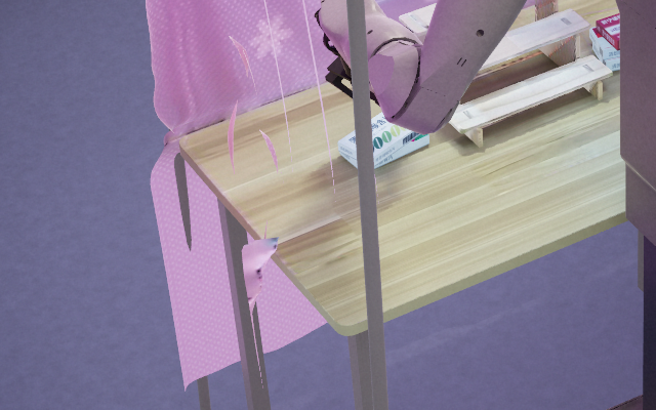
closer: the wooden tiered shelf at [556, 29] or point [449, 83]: point [449, 83]
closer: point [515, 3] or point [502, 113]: point [515, 3]
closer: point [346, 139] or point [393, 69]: point [393, 69]
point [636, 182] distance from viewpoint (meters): 3.35
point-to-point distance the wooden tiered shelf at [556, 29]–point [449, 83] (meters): 0.81
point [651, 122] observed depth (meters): 3.21
